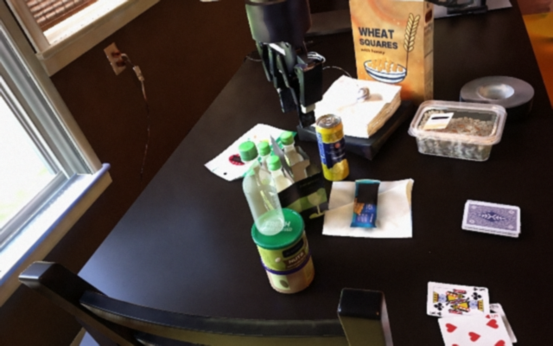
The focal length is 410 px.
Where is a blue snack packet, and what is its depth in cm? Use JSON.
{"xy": [367, 191], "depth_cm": 85.1}
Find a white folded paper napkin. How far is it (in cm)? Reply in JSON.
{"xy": [387, 211], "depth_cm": 82.1}
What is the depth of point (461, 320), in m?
0.617
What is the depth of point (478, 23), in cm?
140.9
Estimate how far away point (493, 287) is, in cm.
65.4
